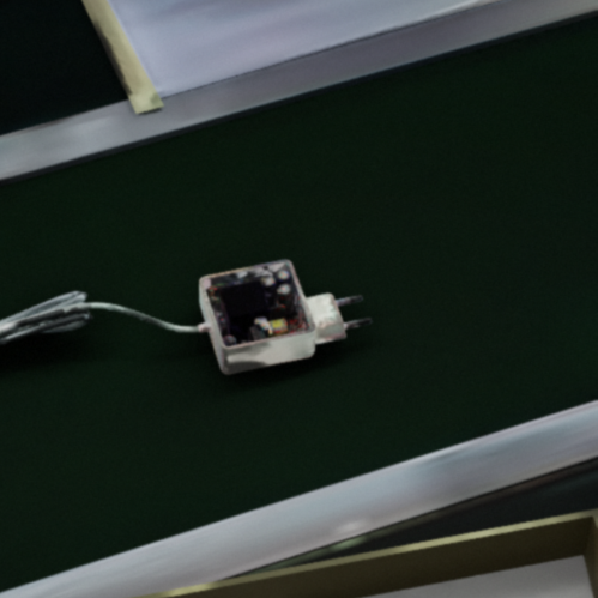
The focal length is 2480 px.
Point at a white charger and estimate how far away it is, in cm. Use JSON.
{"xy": [240, 322], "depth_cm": 150.8}
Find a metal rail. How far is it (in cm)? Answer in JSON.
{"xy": [357, 67], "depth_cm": 166.6}
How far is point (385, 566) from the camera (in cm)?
133.2
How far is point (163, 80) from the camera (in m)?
1.66
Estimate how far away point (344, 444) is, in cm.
147.6
